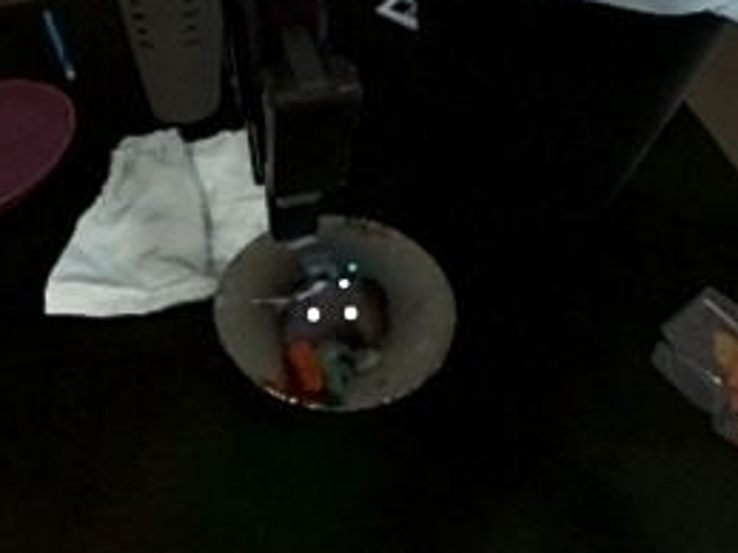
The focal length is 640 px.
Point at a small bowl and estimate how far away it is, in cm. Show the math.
Location: (406, 340)
Opposite edges: (225, 350), (450, 290)
Size in the image = √((450 − 225)² + (350 − 290)²) = 233 px
Physical size ≈ 12.3 cm
Distance from the camera = focal length × physical size ÷ size in the image = 640 × 12.3 ÷ 233 = 33.8 cm
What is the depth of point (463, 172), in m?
0.435
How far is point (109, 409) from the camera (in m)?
0.348
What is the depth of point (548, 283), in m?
0.404
